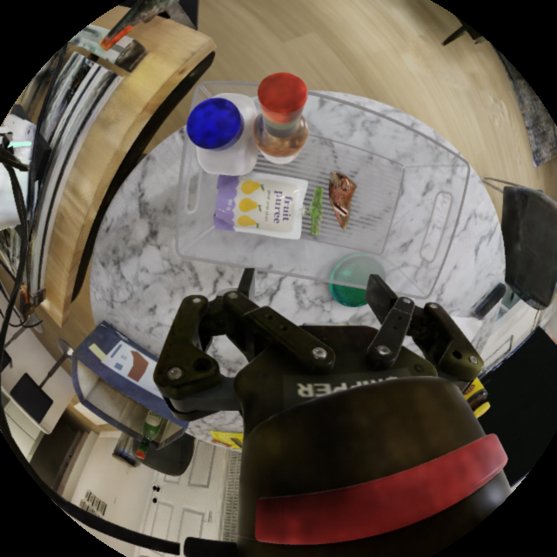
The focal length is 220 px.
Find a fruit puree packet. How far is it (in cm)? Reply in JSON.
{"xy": [251, 204], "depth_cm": 24.2}
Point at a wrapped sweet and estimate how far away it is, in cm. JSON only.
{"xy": [338, 181], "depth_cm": 25.2}
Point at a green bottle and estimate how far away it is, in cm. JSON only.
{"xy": [154, 419], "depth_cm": 44.0}
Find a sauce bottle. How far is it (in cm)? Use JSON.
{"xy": [295, 137], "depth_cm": 14.1}
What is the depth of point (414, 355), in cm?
7.8
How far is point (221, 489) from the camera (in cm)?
107.6
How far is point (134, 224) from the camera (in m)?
0.283
